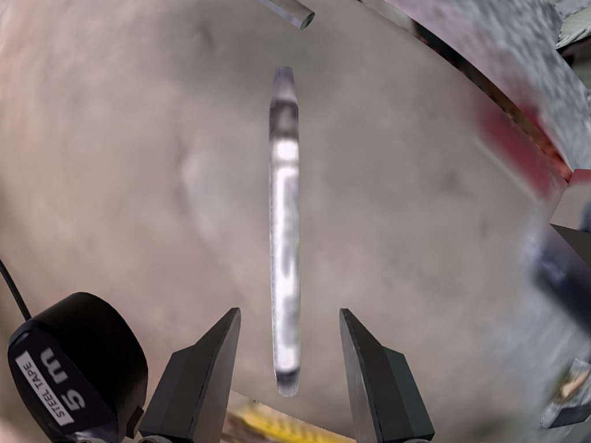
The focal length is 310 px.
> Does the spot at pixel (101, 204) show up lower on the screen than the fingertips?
no
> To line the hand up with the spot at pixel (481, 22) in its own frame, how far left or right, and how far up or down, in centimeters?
right by 7.6cm / up by 11.3cm
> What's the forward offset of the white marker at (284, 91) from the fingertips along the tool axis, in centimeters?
roughly 1.1cm
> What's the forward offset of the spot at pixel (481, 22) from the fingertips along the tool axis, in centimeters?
roughly 1.7cm
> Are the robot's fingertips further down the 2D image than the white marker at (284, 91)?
yes
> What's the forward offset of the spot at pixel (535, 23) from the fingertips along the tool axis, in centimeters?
roughly 1.9cm
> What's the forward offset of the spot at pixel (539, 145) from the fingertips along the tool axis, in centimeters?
roughly 1.7cm
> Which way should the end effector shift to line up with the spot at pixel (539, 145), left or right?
right
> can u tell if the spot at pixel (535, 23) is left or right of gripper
right
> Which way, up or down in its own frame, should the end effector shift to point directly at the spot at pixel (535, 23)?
up
